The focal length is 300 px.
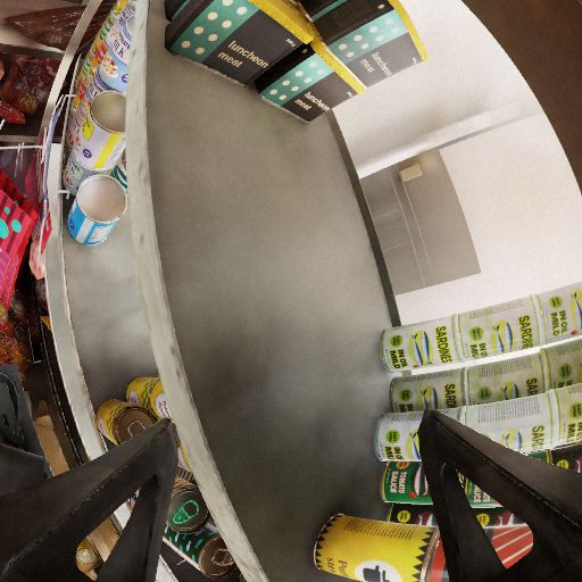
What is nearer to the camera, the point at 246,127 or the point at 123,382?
the point at 246,127

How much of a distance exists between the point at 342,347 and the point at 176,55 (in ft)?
0.941

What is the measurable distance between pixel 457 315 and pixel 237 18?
33.4 cm

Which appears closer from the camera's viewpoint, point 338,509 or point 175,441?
point 175,441

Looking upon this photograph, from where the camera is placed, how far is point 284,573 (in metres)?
0.137

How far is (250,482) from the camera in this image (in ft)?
0.477

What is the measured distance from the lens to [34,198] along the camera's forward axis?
1.376 ft

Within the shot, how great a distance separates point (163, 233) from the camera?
0.475 feet

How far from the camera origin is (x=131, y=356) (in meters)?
0.377

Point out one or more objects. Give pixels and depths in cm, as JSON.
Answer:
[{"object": "blue white can", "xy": [94, 215], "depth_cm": 30.5}, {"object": "yellow white milk can", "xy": [108, 139], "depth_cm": 26.4}, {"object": "luncheon meat tin", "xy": [256, 35], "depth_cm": 17.4}]

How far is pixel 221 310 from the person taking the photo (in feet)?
0.537

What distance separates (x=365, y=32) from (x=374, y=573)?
41.2 centimetres

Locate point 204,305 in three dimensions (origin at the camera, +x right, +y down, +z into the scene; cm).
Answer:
(-4.7, 0.8, 15.6)

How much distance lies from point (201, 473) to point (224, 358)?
0.064 m

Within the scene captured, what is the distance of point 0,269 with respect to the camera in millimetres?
364

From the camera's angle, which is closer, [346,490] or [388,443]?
[346,490]

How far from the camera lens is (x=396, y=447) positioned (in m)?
0.244

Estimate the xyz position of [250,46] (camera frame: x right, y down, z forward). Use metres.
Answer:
(-0.033, -0.202, 0.184)
